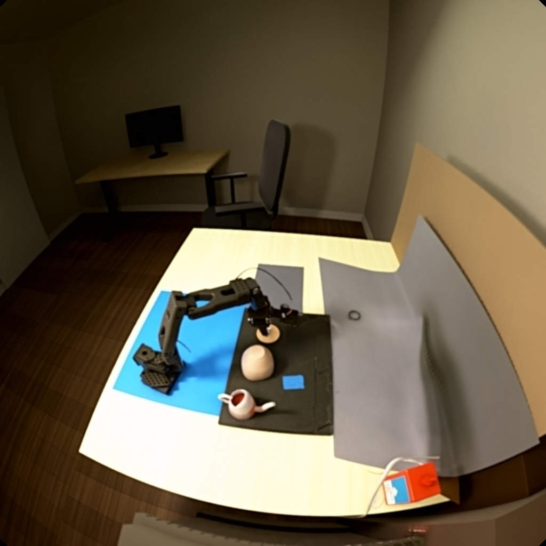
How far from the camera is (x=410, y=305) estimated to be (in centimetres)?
74.9

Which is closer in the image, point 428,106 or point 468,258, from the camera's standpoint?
point 468,258

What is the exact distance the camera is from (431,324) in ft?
2.042

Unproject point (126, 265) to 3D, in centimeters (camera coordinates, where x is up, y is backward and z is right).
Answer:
(6.9, -210.5, -131.2)

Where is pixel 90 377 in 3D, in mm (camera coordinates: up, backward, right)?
(-650, -1264, -1132)

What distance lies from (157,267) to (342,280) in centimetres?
171.7

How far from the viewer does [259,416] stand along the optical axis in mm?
526

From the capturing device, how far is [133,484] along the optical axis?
0.842 meters

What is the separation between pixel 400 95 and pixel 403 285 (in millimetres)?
1577

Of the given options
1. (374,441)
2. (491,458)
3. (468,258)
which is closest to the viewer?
(491,458)

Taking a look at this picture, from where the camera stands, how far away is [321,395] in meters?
0.566

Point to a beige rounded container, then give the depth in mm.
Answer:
(253, 366), 573 mm

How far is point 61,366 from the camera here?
50.67 inches

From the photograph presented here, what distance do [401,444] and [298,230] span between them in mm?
2238

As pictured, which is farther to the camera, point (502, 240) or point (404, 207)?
point (404, 207)

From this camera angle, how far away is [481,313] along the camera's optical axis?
424 millimetres

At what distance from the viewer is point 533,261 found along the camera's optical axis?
11.57 inches

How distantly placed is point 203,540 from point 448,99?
175.4cm

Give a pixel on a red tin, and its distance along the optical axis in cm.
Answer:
(419, 486), 29.3 cm
